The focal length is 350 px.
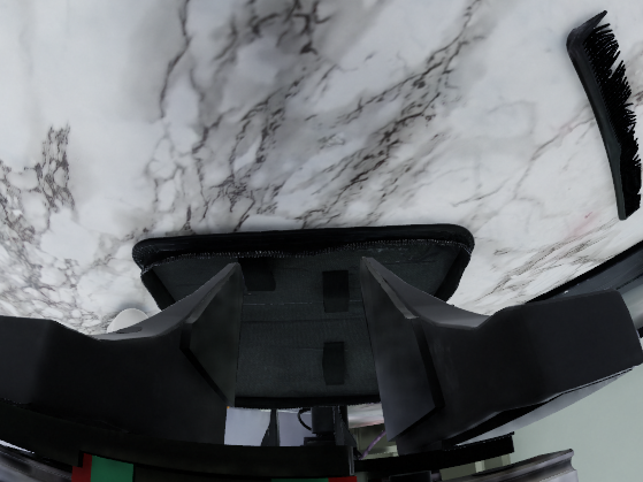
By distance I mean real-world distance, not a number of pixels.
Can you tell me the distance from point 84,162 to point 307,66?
11.2 cm

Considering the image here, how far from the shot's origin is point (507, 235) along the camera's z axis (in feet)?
0.67

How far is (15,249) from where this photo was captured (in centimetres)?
18.7

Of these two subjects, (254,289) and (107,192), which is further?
(254,289)

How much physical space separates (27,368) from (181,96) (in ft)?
0.36

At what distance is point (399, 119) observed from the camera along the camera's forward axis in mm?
133

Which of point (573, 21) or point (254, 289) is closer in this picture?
point (573, 21)

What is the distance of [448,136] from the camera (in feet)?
0.46

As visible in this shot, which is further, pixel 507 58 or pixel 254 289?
pixel 254 289

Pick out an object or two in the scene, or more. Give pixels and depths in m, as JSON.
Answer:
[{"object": "black comb", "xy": [607, 113], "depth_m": 0.120}]

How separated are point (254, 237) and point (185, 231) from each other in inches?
1.58

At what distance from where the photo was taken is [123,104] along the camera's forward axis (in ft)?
0.38

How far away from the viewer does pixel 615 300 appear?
39 millimetres

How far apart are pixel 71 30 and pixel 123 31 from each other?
0.070 feet

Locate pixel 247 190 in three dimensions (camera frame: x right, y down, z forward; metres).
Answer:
(-0.035, -0.024, 0.162)

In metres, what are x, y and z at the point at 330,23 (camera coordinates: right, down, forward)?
(0.003, -0.071, 0.099)

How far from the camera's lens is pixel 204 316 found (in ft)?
0.31

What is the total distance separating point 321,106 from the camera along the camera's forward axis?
12.7 centimetres
